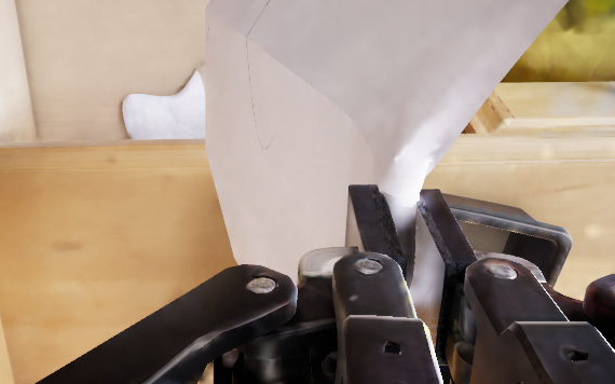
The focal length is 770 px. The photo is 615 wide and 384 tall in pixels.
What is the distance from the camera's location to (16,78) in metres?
0.586

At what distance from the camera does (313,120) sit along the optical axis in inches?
9.30

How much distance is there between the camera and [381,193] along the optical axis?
162 millimetres

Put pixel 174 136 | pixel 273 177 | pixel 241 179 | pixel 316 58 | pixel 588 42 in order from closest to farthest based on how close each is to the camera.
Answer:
1. pixel 316 58
2. pixel 273 177
3. pixel 241 179
4. pixel 174 136
5. pixel 588 42

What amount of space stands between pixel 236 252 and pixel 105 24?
284 mm

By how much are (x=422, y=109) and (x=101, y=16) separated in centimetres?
46.8

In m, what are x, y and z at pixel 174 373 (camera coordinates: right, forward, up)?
(-0.017, 0.100, -0.024)

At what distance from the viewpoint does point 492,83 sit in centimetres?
17.4

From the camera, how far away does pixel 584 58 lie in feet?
2.361

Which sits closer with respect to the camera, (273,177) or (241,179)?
(273,177)

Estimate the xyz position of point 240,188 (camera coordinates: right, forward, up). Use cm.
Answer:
(-2.9, 32.7, 0.2)

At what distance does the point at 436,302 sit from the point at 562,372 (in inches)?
1.82

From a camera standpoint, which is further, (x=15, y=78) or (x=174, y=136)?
(x=174, y=136)

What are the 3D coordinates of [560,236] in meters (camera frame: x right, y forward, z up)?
(0.153, 0.466, -0.027)

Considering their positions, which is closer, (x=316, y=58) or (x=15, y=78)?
(x=316, y=58)

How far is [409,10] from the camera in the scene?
0.724 feet

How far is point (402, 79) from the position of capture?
199 millimetres

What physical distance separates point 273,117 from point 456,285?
5.92 inches

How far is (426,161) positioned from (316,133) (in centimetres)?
7.1

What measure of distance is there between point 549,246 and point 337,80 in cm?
30.0

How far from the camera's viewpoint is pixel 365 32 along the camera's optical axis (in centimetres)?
23.1

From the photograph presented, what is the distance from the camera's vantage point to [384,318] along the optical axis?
10.4 cm

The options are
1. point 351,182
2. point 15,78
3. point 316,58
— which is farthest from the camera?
point 15,78
